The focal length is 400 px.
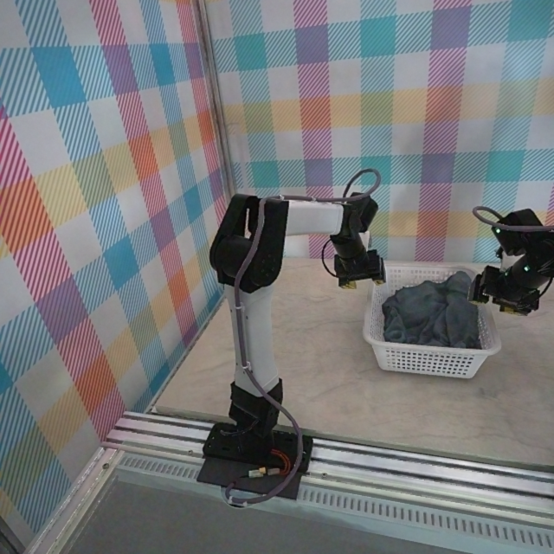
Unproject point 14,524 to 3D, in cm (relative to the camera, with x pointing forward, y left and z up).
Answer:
(61.9, 40.6, -38.2)

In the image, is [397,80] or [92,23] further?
[397,80]

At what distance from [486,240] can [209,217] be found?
85.8cm

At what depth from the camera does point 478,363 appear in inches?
31.45

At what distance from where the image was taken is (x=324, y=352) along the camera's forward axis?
3.172ft

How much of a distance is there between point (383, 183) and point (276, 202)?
773 millimetres

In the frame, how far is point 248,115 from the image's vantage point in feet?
4.031

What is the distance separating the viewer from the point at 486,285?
76.2 cm

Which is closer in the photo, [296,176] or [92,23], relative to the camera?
[92,23]

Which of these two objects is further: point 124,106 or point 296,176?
point 296,176

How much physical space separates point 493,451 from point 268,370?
0.421 m

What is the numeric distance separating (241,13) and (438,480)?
1.201 metres

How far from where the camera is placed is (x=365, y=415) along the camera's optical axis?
79.2cm

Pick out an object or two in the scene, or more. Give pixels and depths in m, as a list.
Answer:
- white plastic basket (371, 324): 0.902 m

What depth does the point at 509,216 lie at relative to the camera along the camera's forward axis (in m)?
0.697

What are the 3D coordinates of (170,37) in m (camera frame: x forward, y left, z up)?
(0.989, 0.262, 0.591)

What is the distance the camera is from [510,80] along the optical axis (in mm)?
1020

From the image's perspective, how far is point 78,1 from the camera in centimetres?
69.9
